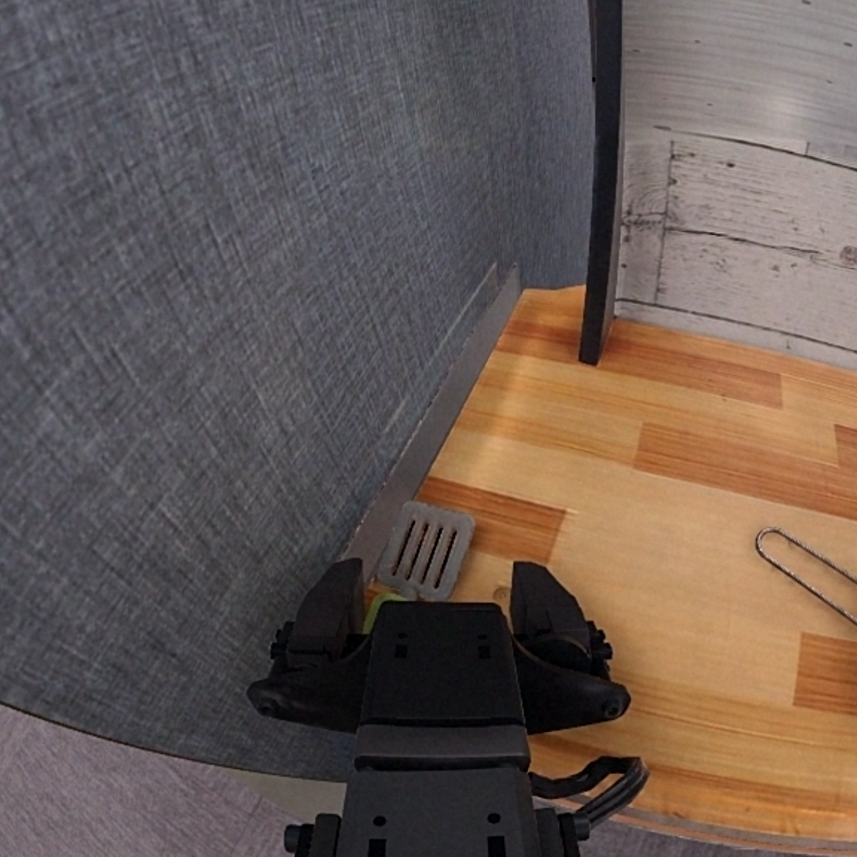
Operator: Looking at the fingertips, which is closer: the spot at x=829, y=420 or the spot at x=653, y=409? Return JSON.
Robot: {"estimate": "spot at x=653, y=409"}
